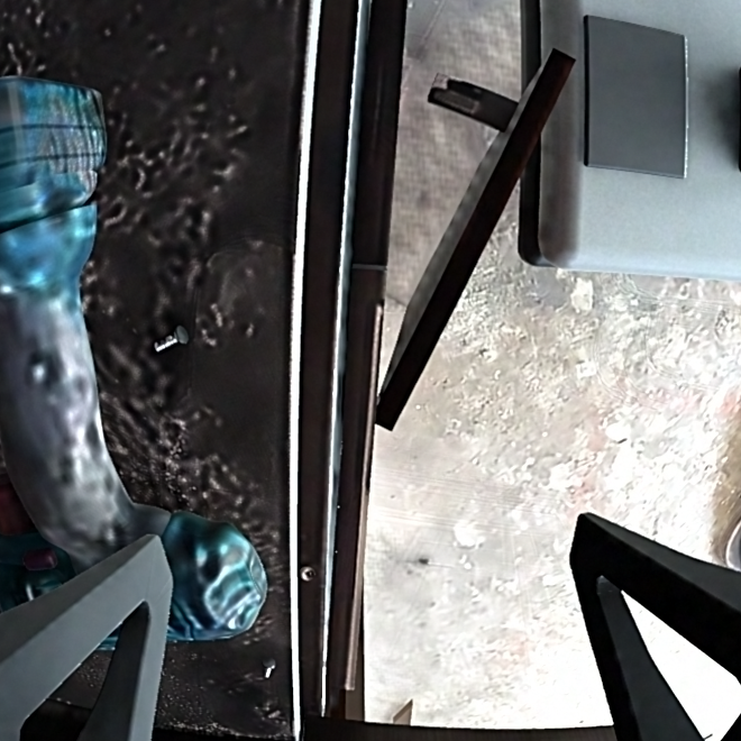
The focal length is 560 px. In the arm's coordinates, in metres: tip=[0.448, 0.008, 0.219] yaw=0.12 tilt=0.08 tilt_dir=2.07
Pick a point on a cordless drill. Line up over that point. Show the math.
Cordless drill: at (18, 244)
Going straight down, the gripper lands at: (366, 346)
Offset right in the picture ~ -0.095 m
Offset up in the picture ~ 0.067 m
Picture right, in the arm's axes = (cos(yaw), sin(yaw)) = (cos(0.12), sin(0.12)) = (0.993, 0.120)
Picture up, in the arm's axes = (-sin(yaw), cos(yaw)) = (-0.120, 0.993)
Move = offset right * picture right + offset up * picture up = -0.095 * (0.993, 0.120) + 0.067 * (-0.120, 0.993) = (-0.102, 0.055) m
New position = tip + move = (0.448, 0.008) + (-0.102, 0.055) = (0.346, 0.063) m
Distance to move = sqrt((-0.102)**2 + 0.055**2) = 0.116 m
Lined up before the move (within 0.02 m)? 0.116 >= 0.02, so no
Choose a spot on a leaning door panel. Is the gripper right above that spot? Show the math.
Leaning door panel: at (502, 112)
Going straight down, the gripper lands at: (366, 346)
Offset right in the picture ~ 0.112 m
Offset up in the picture ~ 0.134 m
Picture right, in the arm's axes = (cos(yaw), sin(yaw)) = (cos(0.12), sin(0.12)) = (0.993, 0.120)
Picture up, in the arm's axes = (-sin(yaw), cos(yaw)) = (-0.120, 0.993)
Move = offset right * picture right + offset up * picture up = 0.112 * (0.993, 0.120) + 0.134 * (-0.120, 0.993) = (0.095, 0.147) m
New position = tip + move = (0.448, 0.008) + (0.095, 0.147) = (0.543, 0.155) m
Distance to move = sqrt(0.095**2 + 0.147**2) = 0.175 m
Lined up (within 0.02 m)? 0.175 >= 0.02, so no
